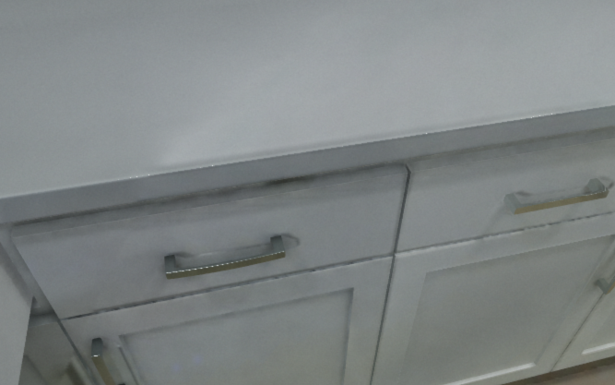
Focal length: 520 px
[INFO] the spot at (353, 270) → the drawer near (172, 257) length (cm): 27.1
[INFO] measured depth of the spot at (353, 270) (cm): 77.9
[INFO] the spot at (430, 246) vs the cupboard door near (235, 373) closest: spot at (430, 246)
[INFO] front-most of the spot at (384, 284), the drawer near (172, 257): drawer near (172, 257)
[INFO] nearer to lens (the spot at (300, 68) / the spot at (188, 340)): spot at (300, 68)
[INFO] the spot at (315, 104) depth (from camera) (cm): 64.2
[INFO] viewer distance to the spot at (86, 312) (cm): 69.8
